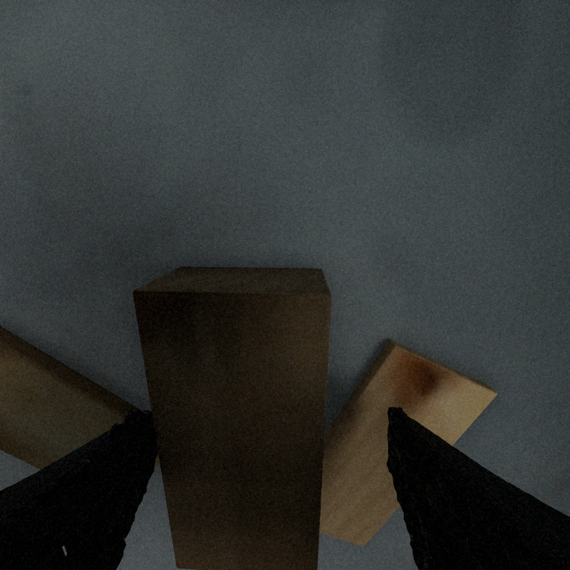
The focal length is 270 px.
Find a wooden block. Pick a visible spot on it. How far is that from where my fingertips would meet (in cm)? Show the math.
Where the fingertips would meet: at (271, 425), depth ≈ 9.0 cm
Wooden block: at (217, 361), depth ≈ 7.0 cm
Forward = object depth − fingertip depth = 7.0 − 9.0 = -2.0 cm
Right of the fingertips ≈ -1.3 cm
Down from the fingertips ≈ -2.7 cm
Total distance = √(forward² + right² + down²) = √((-2.0)² + (-1.3)² + (-2.7)²) = 3.6 cm
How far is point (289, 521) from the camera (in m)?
0.09
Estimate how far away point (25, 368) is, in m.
0.10
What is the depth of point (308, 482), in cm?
8.0
